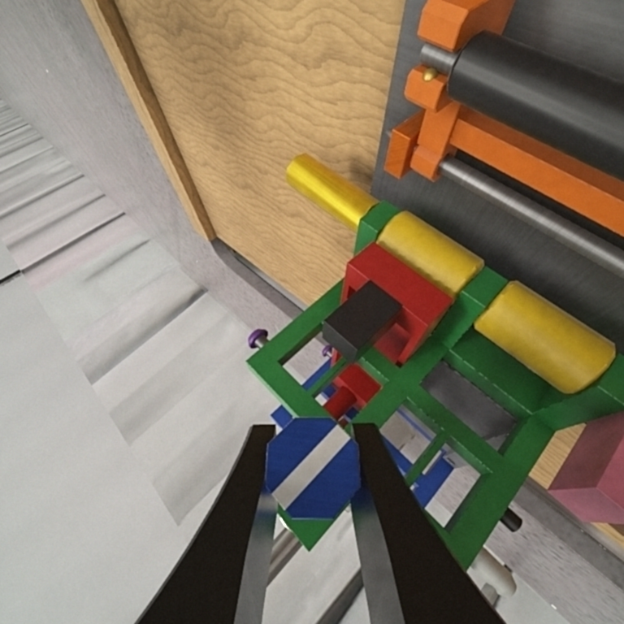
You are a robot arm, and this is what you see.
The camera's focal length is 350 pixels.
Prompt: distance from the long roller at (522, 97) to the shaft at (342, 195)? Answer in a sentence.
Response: The estimated distance from the shaft at (342, 195) to the long roller at (522, 97) is 3.2 inches.

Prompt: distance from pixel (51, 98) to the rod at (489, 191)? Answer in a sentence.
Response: The estimated distance from the rod at (489, 191) to pixel (51, 98) is 32.4 inches.

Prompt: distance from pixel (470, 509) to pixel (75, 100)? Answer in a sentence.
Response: The estimated distance from pixel (75, 100) to pixel (470, 509) is 26.6 inches.

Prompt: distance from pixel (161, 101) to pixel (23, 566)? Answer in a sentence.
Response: The estimated distance from pixel (23, 566) to pixel (161, 101) is 23.5 inches.

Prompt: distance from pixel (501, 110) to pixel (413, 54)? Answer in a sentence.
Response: The estimated distance from pixel (413, 54) to pixel (501, 110) is 2.3 inches.

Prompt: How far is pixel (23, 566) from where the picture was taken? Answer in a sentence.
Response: Pixel (23, 566) is at a depth of 17.9 inches.

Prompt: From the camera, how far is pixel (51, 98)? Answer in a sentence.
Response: Measured from the camera, pixel (51, 98) is 24.9 inches away.

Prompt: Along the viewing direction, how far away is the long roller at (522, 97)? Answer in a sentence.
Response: The long roller at (522, 97) lies at roughly 2.9 inches from the camera.

